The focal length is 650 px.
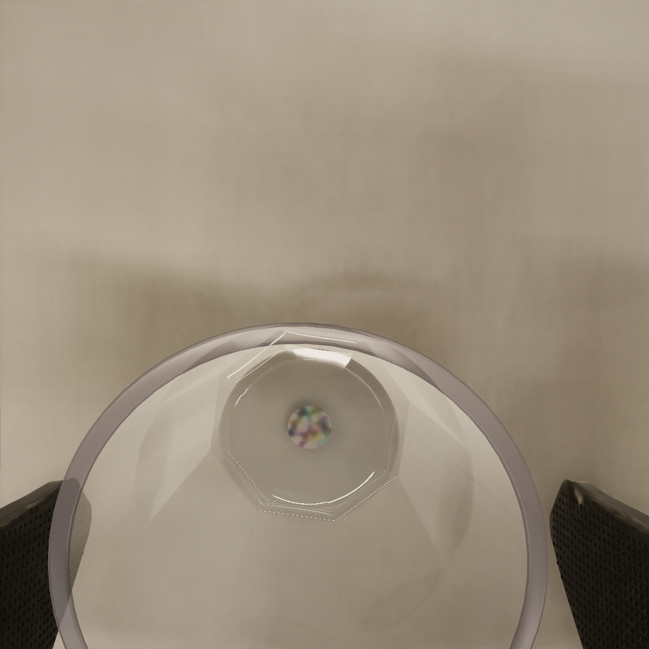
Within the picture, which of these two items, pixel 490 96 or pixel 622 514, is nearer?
pixel 622 514

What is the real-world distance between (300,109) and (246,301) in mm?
46

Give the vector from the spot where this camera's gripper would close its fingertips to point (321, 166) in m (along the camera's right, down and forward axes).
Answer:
(0.000, -0.063, 0.036)

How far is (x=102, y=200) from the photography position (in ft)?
0.497

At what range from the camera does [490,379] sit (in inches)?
6.14

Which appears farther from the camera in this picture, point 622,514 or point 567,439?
point 567,439

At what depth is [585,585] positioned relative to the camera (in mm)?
107

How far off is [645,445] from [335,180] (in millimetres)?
99

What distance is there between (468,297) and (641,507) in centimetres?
6.8

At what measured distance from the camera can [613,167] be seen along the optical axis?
151 mm

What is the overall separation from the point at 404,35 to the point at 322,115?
26 mm

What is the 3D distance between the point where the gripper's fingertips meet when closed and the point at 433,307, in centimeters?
5.6

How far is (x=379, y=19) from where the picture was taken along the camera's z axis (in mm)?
147

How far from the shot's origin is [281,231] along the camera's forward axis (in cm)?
15.2

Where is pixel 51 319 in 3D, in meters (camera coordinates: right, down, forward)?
(-0.065, -0.001, 0.154)

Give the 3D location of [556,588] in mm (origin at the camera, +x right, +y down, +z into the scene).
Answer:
(58, 66, 161)

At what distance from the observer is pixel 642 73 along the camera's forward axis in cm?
14.9

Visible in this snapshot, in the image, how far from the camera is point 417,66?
5.85 inches

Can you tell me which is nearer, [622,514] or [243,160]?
[622,514]

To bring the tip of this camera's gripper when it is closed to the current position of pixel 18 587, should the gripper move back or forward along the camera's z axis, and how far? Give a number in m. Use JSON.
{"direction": "back", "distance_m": 0.020}

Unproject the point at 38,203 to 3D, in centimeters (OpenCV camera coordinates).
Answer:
(-6.7, -2.8, 15.1)

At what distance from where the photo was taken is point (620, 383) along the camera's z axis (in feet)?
0.512

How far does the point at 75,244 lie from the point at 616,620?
0.435ft

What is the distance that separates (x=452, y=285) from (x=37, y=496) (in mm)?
98

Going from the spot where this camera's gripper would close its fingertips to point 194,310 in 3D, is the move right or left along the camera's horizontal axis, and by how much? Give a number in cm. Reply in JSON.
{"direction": "left", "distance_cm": 3.1}
